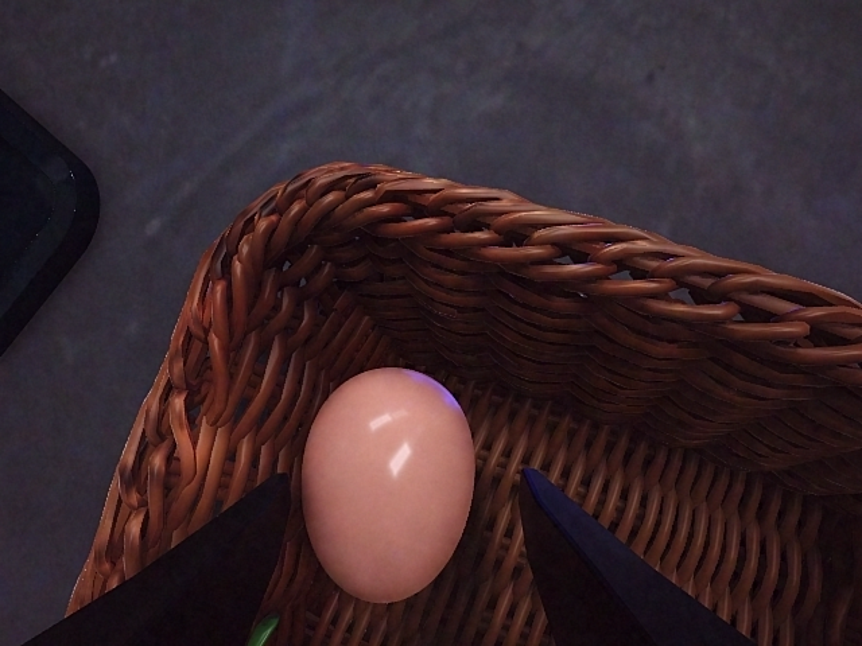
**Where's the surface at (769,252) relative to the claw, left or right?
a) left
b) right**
b

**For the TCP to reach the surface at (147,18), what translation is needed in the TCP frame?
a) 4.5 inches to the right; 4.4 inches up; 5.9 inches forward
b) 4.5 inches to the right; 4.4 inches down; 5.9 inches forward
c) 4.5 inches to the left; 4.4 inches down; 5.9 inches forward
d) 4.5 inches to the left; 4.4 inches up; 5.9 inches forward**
d

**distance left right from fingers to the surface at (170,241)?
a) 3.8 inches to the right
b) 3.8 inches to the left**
b

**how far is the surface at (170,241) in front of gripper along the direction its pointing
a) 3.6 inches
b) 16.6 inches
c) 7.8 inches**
a

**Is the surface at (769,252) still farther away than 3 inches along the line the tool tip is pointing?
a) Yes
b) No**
b

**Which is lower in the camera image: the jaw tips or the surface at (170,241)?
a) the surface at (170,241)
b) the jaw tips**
b

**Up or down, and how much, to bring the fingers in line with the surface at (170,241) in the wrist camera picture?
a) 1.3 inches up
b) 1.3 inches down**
a

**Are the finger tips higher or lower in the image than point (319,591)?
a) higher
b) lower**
a

